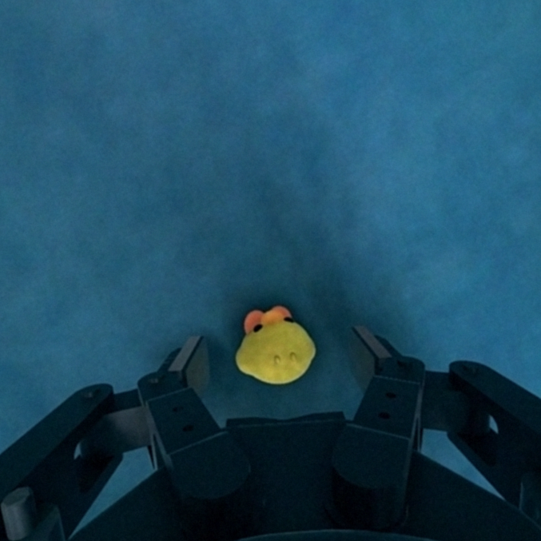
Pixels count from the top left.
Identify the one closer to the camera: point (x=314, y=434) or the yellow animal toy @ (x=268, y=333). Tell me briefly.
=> Point (x=314, y=434), I think.
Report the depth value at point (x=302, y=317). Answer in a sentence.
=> The depth is 0.165 metres.
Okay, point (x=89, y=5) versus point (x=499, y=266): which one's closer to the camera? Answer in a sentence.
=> It's point (x=89, y=5).
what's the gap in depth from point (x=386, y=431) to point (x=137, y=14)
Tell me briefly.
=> Roughly 0.074 metres farther from the camera.
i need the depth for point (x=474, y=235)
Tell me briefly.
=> About 0.160 metres.
